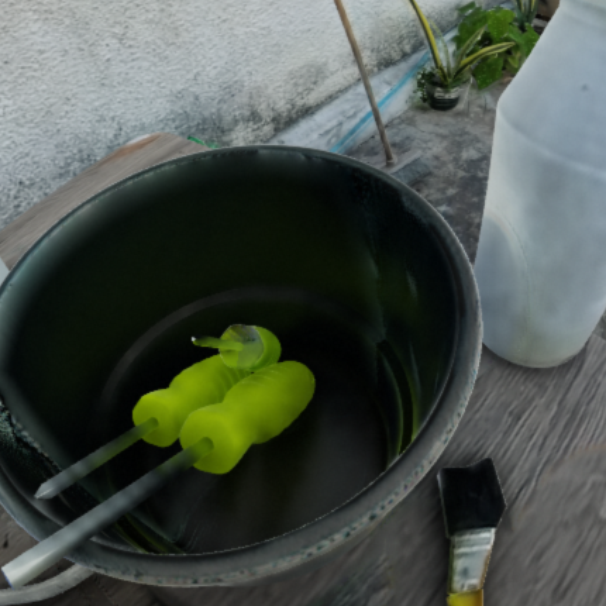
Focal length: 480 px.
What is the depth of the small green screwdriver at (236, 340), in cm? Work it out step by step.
Physical size ≈ 1.7 cm
Edges: (231, 367), (240, 324)
Size in pixels = √((240 − 231)² + (367 − 324)²) = 44 px
Distance from the camera = focal length × physical size ÷ size in pixels = 480 × 1.7 ÷ 44 = 18.5 cm
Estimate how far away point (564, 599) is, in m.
0.18
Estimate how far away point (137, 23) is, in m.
0.85
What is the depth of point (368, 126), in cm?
152.1
